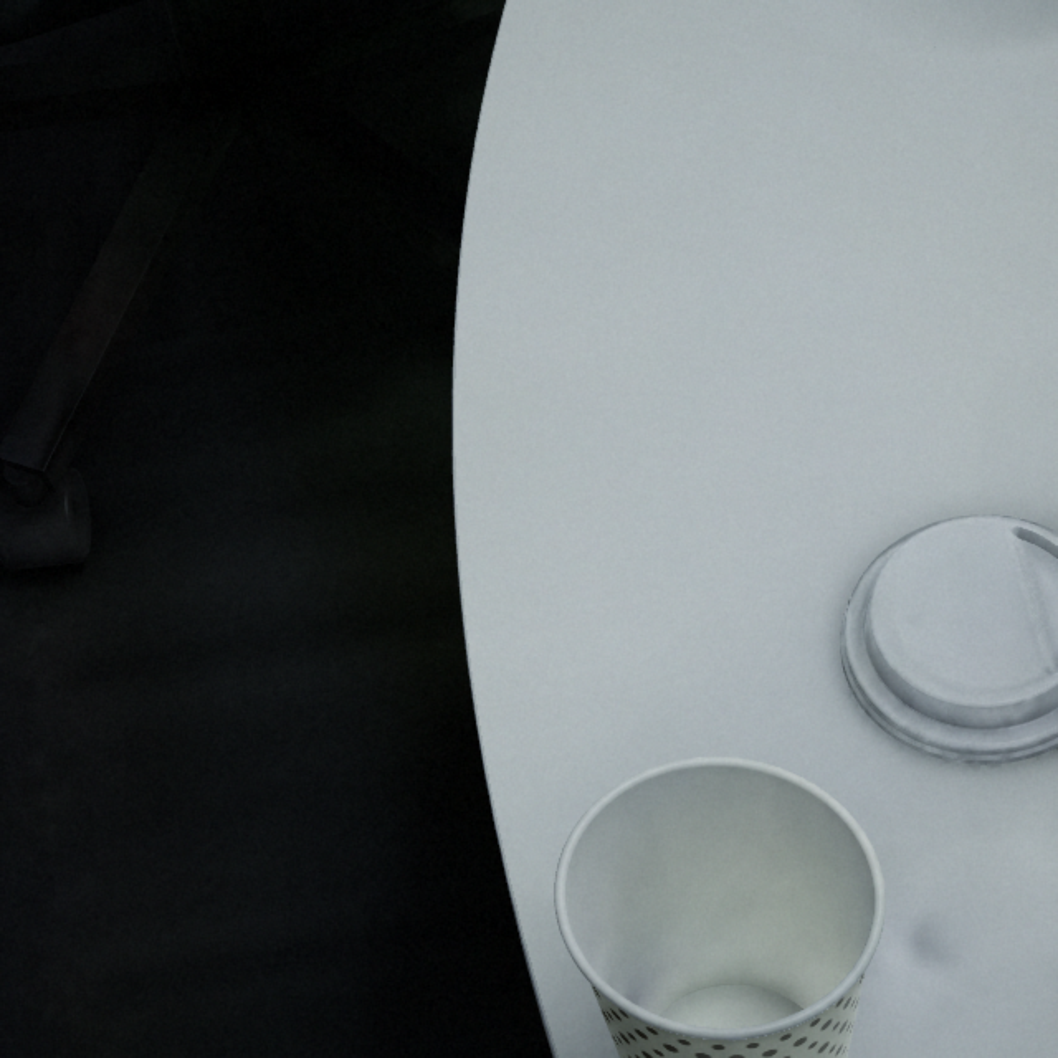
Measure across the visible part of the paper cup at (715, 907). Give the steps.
Real size ≈ 8.8 cm
Edge pixels: (555, 907), (885, 907)
Size in the image = 885 − 555 = 330 px
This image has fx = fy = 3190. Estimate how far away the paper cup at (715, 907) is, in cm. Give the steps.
Distance from the camera = focal length × real size ÷ size in the image = 3190 × 8.8 ÷ 330 = 85.1 cm
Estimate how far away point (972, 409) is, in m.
1.09
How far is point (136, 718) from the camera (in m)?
1.92
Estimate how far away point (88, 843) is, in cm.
187.4
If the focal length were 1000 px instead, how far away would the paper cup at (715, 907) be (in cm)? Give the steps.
Distance from the camera = focal length × real size ÷ size in the image = 1000 × 8.8 ÷ 330 = 26.7 cm
